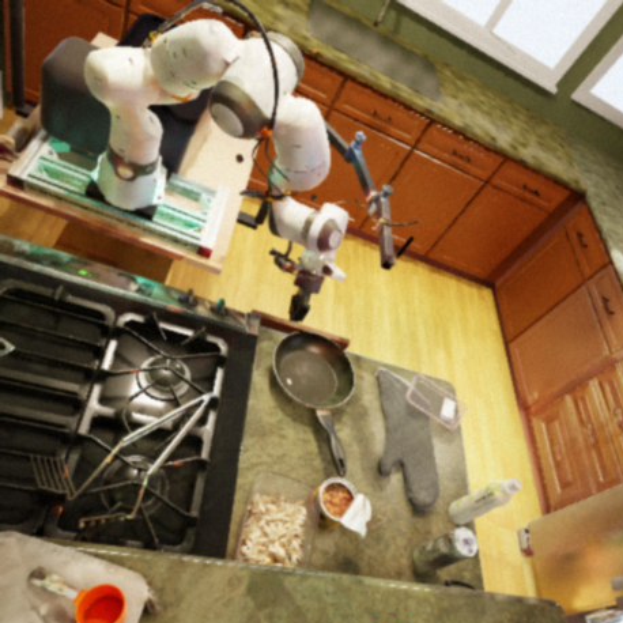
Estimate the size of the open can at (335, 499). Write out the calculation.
Actual size ≈ 5.9 cm
Edges: (323, 491), (347, 508)
Size in pixels = √((347 - 323)² + (508 - 491)²) = 29 px
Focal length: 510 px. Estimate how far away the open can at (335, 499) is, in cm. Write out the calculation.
Depth = focal length × actual size / size in pixels = 510 × 5.9 / 29 = 103.8 cm
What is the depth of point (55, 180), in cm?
129.5
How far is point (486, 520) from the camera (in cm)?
238.4
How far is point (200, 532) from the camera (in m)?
0.897
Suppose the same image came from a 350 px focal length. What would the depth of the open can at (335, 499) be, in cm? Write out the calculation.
Depth = focal length × actual size / size in pixels = 350 × 5.9 / 29 = 71.2 cm
